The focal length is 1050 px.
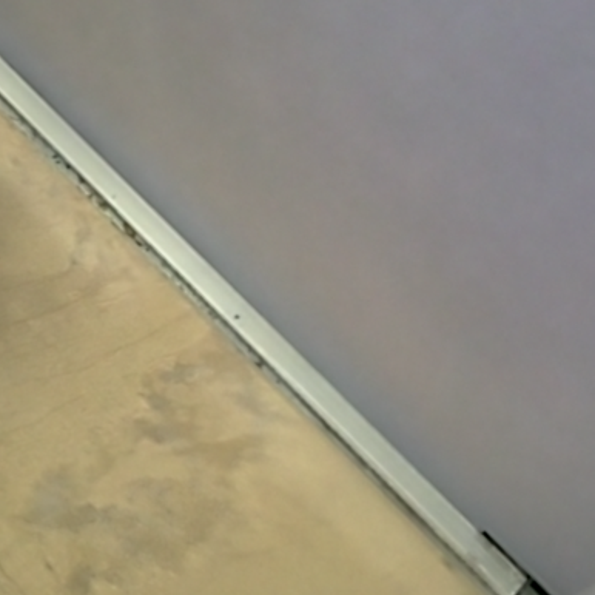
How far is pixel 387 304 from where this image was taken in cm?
60.6

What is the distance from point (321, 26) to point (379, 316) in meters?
0.191

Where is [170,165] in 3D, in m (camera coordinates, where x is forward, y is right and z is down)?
(0.702, -0.085, -0.088)

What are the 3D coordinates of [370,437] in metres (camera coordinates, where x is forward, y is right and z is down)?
(0.709, 0.049, 0.093)

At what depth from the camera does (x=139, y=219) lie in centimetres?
75.3

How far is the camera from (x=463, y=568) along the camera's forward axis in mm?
688

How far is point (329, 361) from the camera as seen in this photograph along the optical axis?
0.703m

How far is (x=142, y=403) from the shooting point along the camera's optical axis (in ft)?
2.206

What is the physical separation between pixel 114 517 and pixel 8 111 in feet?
1.060

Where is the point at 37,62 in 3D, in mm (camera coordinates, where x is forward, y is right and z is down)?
(757, -186, -170)

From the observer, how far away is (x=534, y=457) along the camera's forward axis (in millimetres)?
589

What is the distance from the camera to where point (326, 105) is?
1.752 feet

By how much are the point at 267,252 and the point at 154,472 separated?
0.498ft

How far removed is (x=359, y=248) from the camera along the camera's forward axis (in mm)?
592

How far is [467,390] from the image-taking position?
0.599 m
